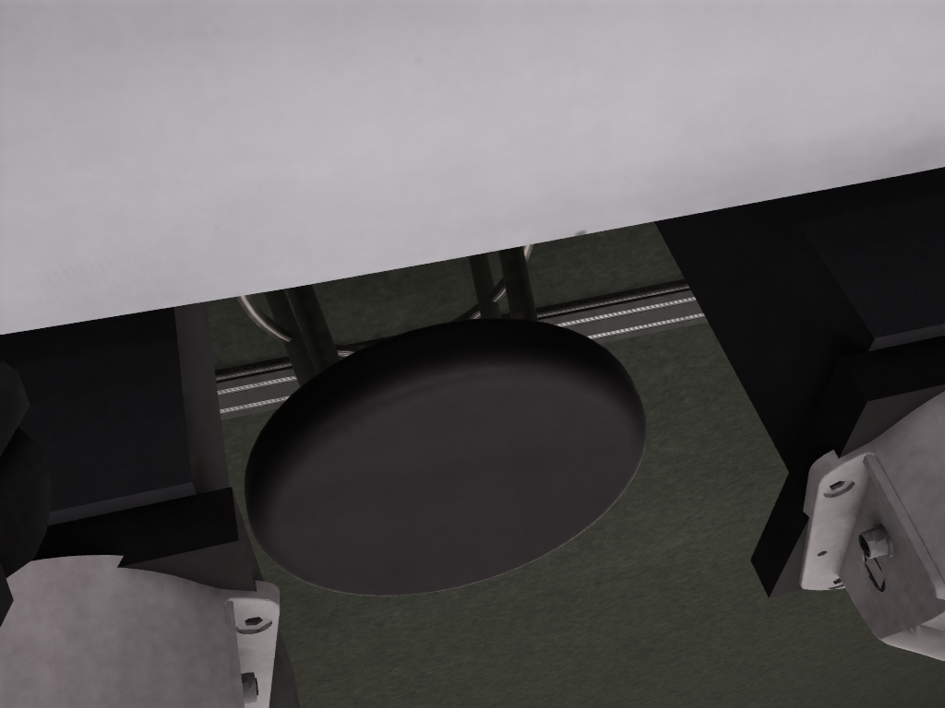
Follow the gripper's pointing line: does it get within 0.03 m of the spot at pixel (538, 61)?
No
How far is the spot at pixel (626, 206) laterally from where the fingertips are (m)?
0.053 m to the right
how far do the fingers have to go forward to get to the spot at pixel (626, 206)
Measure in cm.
26.9 cm
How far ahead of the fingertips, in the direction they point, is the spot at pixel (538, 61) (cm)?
24.1 cm
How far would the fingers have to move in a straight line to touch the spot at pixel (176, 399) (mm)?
400 mm
